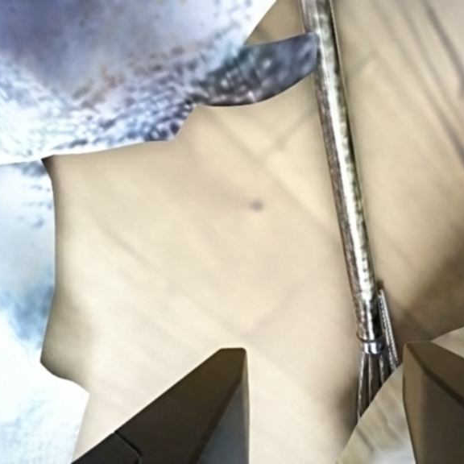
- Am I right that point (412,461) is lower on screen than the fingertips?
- Yes
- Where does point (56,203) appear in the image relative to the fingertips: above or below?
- Above
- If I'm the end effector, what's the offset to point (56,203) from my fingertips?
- Left 5.1 centimetres, then up 1.8 centimetres, then forward 4.1 centimetres
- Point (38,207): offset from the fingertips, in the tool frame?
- Left 5.3 centimetres, then up 1.8 centimetres, then forward 3.4 centimetres
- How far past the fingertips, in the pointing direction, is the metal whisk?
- 4.1 centimetres
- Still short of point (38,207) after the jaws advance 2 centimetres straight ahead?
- Yes
